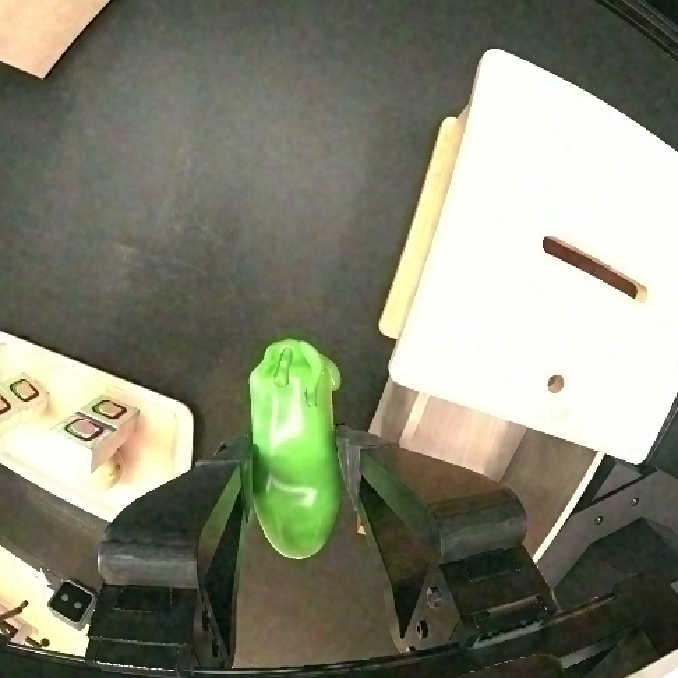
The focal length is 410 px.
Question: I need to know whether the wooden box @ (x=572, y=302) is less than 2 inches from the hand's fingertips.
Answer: no

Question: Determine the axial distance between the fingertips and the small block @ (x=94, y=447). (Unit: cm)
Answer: 8.6 centimetres

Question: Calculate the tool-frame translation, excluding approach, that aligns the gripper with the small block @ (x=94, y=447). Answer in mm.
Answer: 122 millimetres to the left, 66 millimetres down

